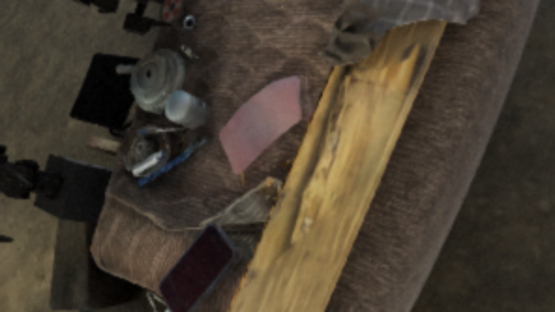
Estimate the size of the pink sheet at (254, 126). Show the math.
Physical span ≈ 18.0 cm
Opposite edges: (226, 152), (299, 87)
Apparent span = √((299 − 226)² + (152 − 87)²) = 98 px
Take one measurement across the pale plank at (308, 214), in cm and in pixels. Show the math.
Physical span ≈ 11.9 cm
Opposite edges: (277, 201), (355, 235)
Apparent span = √((355 − 277)² + (235 − 201)²) = 85 px
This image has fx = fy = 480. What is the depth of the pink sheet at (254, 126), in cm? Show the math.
Depth = focal length × physical span ÷ apparent span = 480 × 18.0 ÷ 98 = 88.2 cm
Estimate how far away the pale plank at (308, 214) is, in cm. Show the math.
Depth = focal length × physical span ÷ apparent span = 480 × 11.9 ÷ 85 = 67.2 cm
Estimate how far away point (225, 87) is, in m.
0.937
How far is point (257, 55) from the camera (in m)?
0.907
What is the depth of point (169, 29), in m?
1.079
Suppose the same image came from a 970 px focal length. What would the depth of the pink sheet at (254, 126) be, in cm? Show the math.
Depth = focal length × physical span ÷ apparent span = 970 × 18.0 ÷ 98 = 178.2 cm
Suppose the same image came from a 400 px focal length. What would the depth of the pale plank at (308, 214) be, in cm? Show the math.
Depth = focal length × physical span ÷ apparent span = 400 × 11.9 ÷ 85 = 56.0 cm
